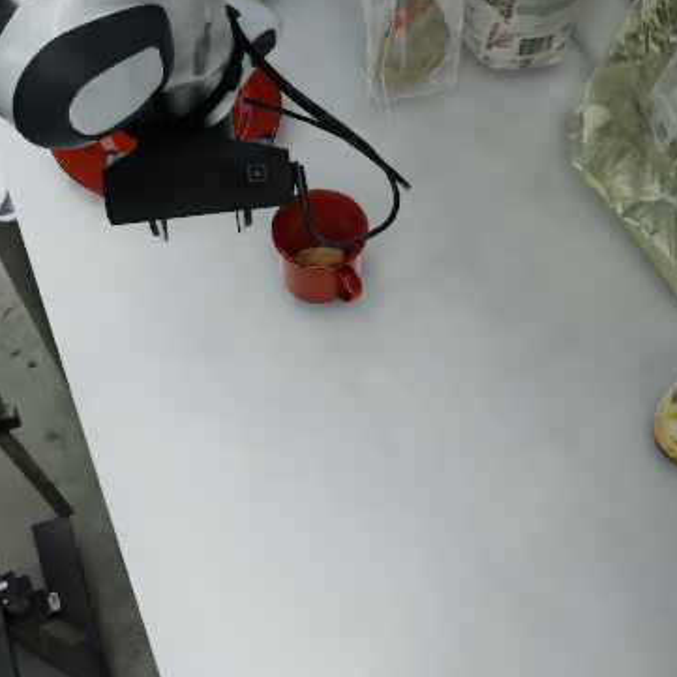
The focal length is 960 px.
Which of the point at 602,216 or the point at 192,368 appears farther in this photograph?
the point at 602,216

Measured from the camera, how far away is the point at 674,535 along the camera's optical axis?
2.820 feet

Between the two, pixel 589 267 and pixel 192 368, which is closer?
pixel 192 368

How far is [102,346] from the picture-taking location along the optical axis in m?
0.937

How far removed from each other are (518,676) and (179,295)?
481 mm

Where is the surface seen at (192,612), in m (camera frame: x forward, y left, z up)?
(0.812, 0.126, -0.237)

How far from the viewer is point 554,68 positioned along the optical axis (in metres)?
1.122

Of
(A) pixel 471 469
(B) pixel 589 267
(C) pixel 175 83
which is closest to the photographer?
(C) pixel 175 83

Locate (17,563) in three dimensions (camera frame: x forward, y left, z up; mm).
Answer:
(1729, 596, -418)

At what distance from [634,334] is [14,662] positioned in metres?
0.647

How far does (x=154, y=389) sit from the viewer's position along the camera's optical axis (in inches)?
36.06

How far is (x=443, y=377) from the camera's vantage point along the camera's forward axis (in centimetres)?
93.0

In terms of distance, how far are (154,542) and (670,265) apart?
55.6 centimetres

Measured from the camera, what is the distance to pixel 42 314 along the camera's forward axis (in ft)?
4.769

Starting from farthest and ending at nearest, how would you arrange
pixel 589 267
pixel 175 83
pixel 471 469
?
pixel 589 267 > pixel 471 469 > pixel 175 83

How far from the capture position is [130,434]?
35.13 inches

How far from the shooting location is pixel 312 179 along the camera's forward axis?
1.041 meters

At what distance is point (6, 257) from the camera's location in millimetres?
1346

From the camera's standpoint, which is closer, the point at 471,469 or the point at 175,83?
the point at 175,83

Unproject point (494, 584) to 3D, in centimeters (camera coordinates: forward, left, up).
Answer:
(83.3, -13.5, -21.3)

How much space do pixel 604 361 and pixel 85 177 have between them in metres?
0.558

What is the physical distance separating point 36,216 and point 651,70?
2.055 feet

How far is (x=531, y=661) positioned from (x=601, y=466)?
19.2 cm
